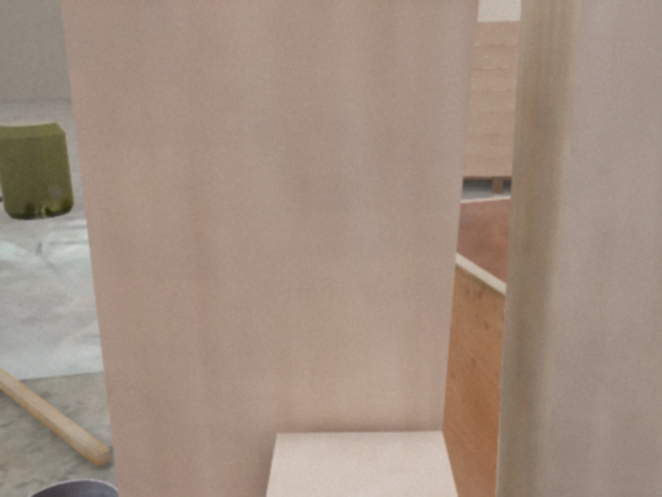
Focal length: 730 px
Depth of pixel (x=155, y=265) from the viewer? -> It's 0.09 meters away.
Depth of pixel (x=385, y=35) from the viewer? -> It's 0.08 meters away.
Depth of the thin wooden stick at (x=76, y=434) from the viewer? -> It's 0.71 meters away.
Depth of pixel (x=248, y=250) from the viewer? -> It's 0.09 meters away.
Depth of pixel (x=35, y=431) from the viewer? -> It's 0.74 meters away.
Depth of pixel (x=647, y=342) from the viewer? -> It's 0.09 meters away.
